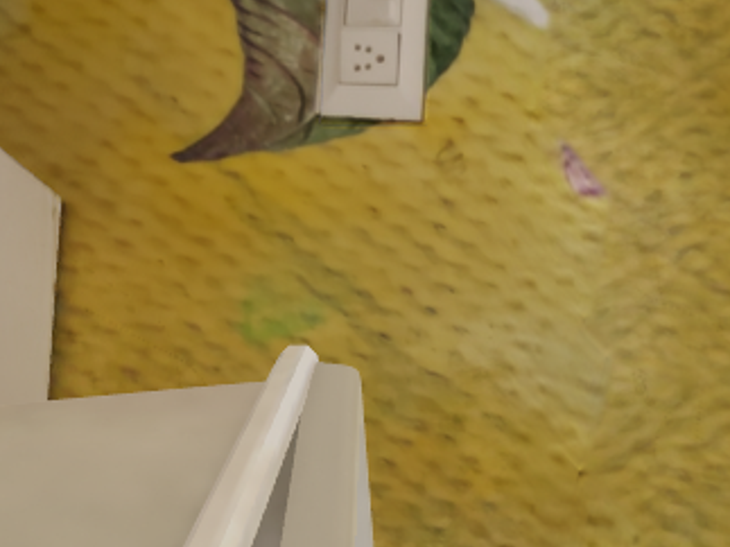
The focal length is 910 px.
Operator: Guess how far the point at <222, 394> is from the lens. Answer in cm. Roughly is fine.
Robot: 37 cm
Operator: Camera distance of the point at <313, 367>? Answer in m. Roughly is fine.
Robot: 0.38 m
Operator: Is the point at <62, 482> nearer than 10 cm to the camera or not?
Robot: no
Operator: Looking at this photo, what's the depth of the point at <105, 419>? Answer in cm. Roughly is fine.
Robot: 36 cm
